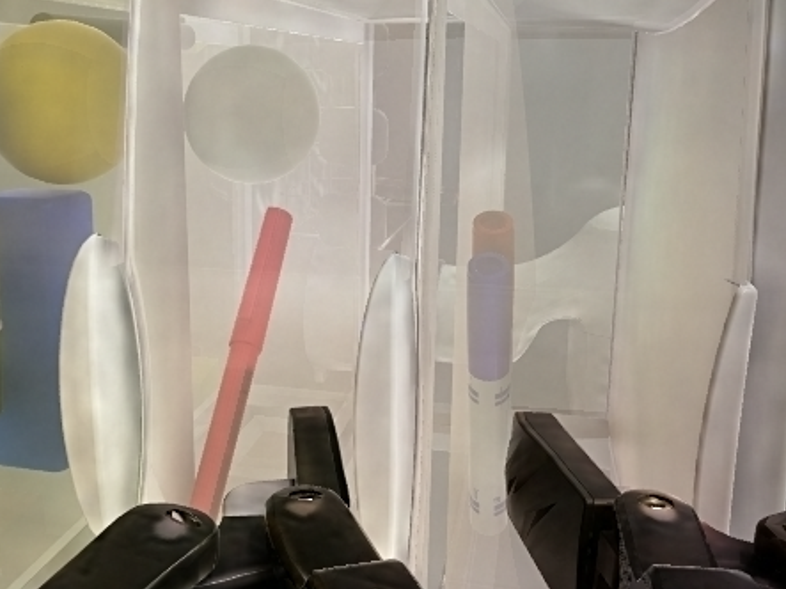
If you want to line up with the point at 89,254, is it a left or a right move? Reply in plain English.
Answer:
Confirmed: left.
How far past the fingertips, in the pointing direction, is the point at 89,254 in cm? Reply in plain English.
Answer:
Something like 7.2 cm.
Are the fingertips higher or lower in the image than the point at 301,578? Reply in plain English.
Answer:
In the image, the fingertips appear higher than the point at 301,578.
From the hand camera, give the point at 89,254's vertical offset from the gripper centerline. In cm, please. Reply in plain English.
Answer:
The point at 89,254 is 2.4 cm up.
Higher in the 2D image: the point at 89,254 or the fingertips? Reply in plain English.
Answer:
The point at 89,254 is higher in the 2D image.
